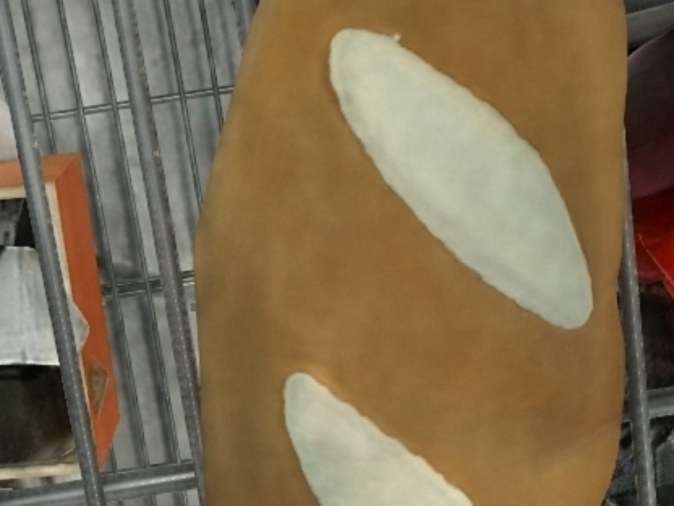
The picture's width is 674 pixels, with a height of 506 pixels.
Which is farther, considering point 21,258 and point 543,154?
point 21,258

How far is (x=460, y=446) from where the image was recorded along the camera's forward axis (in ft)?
0.649

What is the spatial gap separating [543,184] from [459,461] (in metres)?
0.041

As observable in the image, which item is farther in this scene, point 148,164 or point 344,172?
point 148,164

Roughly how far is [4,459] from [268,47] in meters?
0.462

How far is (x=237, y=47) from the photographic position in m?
0.955

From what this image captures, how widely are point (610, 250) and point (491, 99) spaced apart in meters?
0.030

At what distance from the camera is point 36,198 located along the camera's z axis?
236mm

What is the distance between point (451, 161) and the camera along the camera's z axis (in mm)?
186

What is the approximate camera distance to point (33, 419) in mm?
615

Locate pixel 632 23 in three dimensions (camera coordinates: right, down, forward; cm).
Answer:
(14.5, -11.3, 69.8)

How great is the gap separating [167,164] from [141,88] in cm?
74.1

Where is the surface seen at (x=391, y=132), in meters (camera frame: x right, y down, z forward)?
(0.007, -0.016, 0.186)

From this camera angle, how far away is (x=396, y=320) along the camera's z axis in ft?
0.625

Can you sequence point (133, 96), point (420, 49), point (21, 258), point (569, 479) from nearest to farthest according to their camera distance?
1. point (420, 49)
2. point (569, 479)
3. point (133, 96)
4. point (21, 258)

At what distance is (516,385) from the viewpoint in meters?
0.196

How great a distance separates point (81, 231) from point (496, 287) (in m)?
0.458

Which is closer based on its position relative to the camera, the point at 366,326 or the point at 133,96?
the point at 366,326

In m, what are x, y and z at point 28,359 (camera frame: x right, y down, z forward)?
(-0.130, 0.045, 0.588)

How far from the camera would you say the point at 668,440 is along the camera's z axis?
2.510 ft

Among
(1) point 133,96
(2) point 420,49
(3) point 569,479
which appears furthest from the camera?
(1) point 133,96

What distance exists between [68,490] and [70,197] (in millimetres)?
371

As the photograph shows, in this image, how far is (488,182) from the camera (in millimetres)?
187
